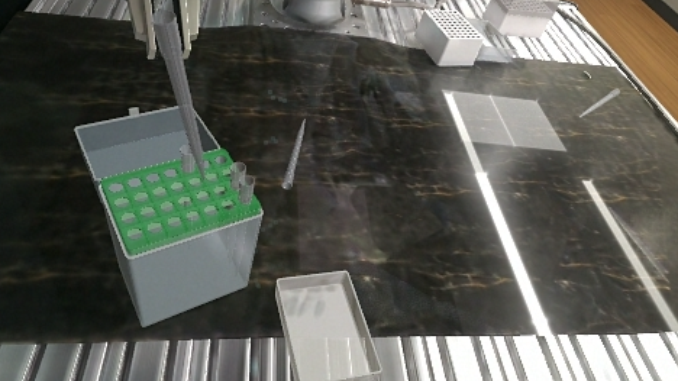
how far between the pipette tip holder @ 125,187 and the white pipette tip box @ 448,48

68.7 cm.

distance from camera to the translucent lid @ 342,346?

50.1 cm.

Is the white pipette tip box @ 448,48 further away from the camera than the pipette tip holder @ 125,187? Reply YES or NO.

YES.

So is the surface at 278,377 further from the camera than 24 cm, would you say? Reply YES or NO.

YES.

please estimate depth for the surface at 506,90

92.8 cm.

how far between the surface at 665,307 and the surface at 278,377

49.4 cm.

What's the distance between the surface at 548,354 and the translucent lid @ 342,346?

23.6 cm.

Looking at this photo, is the surface at 574,365 or the surface at 665,307 farther from where the picture was taken?

The surface at 665,307.

